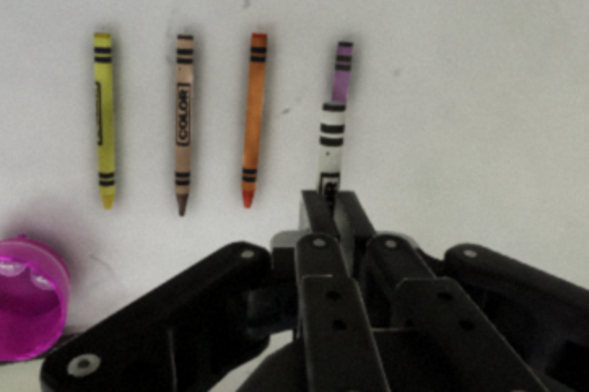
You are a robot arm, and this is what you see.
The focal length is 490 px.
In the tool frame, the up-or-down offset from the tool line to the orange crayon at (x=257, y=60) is 4.4cm up.
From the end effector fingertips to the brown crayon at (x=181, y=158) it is 9.7cm.
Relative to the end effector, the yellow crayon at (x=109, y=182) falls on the left.
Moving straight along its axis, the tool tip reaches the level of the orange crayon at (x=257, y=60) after 8.0cm.
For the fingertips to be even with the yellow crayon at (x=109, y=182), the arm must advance 7.6cm.
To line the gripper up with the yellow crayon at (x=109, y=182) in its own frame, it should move 9.5cm left and 1.5cm down.
